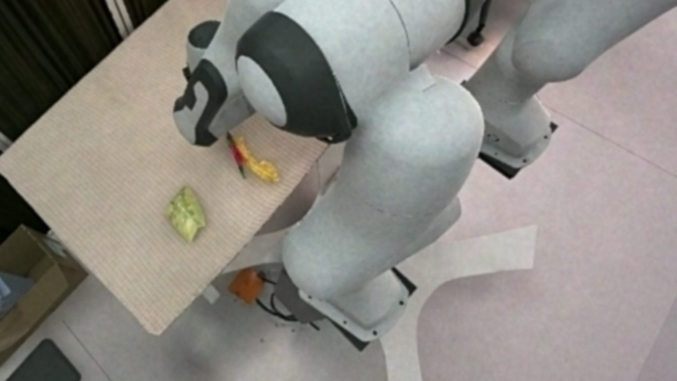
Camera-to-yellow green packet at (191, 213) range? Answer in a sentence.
The z-distance from the camera to the yellow green packet at (191, 213) is 0.901 metres.
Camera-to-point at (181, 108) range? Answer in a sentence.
The z-distance from the camera to the point at (181, 108) is 0.621 metres.
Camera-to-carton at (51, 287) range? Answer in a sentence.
The z-distance from the camera to the carton at (51, 287) is 1.194 metres.
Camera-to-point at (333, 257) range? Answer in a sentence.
The z-distance from the camera to the point at (333, 257) is 0.547 metres.
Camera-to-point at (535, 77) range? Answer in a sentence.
The z-distance from the camera to the point at (535, 77) is 0.789 metres.
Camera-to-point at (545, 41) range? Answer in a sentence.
The z-distance from the camera to the point at (545, 41) is 0.739 metres.
